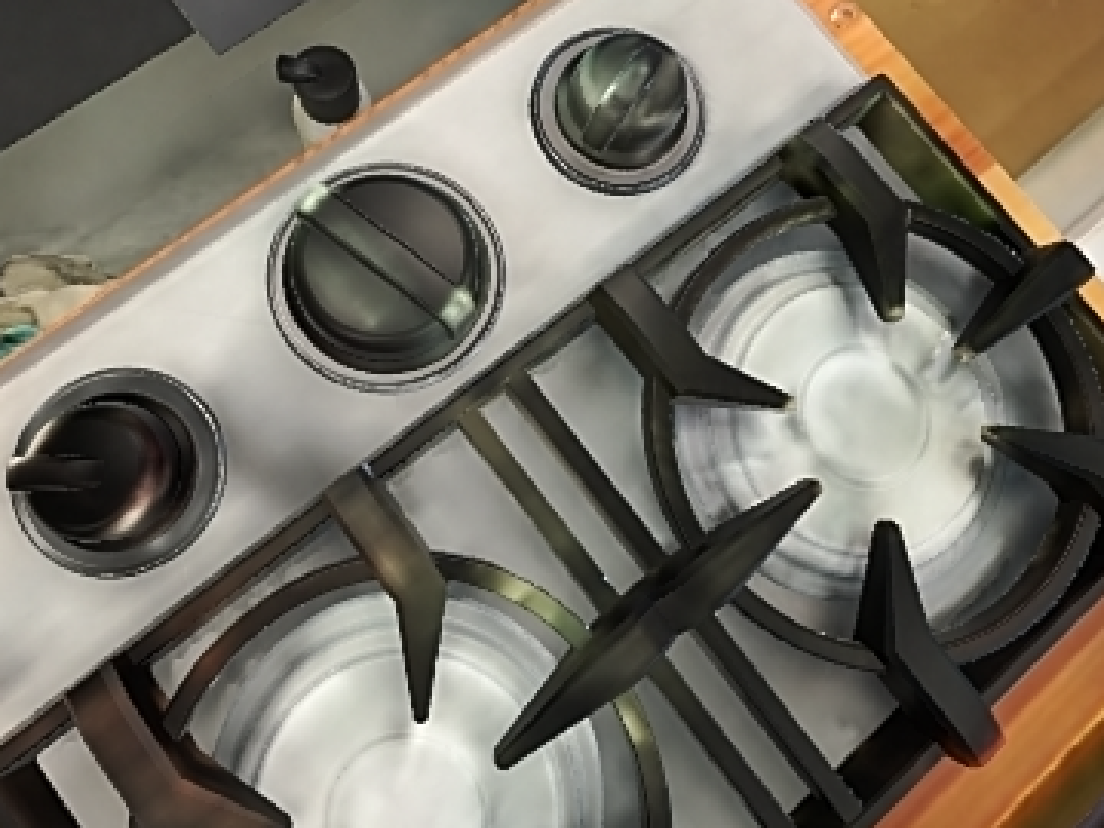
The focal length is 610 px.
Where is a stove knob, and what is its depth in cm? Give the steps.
Position in the image: (633, 81)
Edges: (555, 101), (686, 101)
Span in pixels = 686 - 555 = 131 px
Actual span: about 3.4 cm
Depth = focal length * actual span / span in pixels = 610 * 3.4 / 131 = 15.8 cm
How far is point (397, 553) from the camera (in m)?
0.130
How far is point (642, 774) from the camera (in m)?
0.132
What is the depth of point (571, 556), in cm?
14.2
